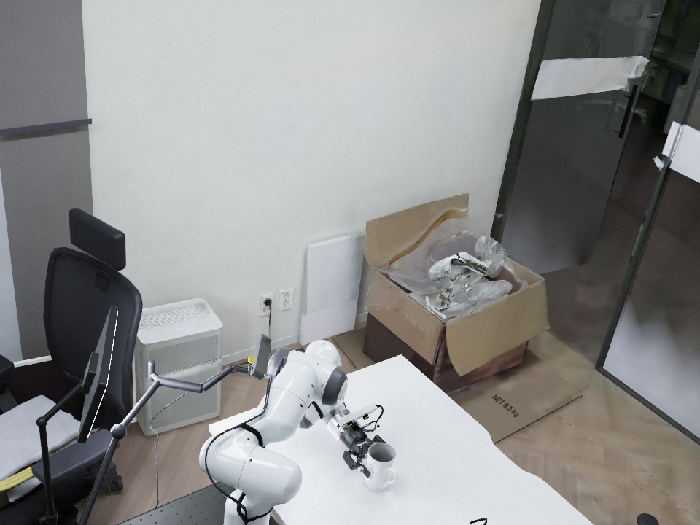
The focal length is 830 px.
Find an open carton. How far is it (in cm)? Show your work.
Pixel: (436, 288)
Endpoints: (422, 204), (473, 383)
Size in the image = sqrt((473 - 422)**2 + (383 - 204)**2) = 186 px
True size ~ 92.9 cm
Depth = focal length * true size / size in the image = 830 * 92.9 / 186 = 414.6 cm
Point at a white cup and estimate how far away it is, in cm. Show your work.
Pixel: (383, 451)
Endpoints: (382, 442), (382, 489)
Size in the image = 489 - 442 = 47 px
True size ~ 14.3 cm
Depth = focal length * true size / size in the image = 830 * 14.3 / 47 = 252.5 cm
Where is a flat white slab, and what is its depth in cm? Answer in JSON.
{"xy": [325, 259], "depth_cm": 411.4}
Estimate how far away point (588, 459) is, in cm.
383.4
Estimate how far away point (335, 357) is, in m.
2.27
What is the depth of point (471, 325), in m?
3.83
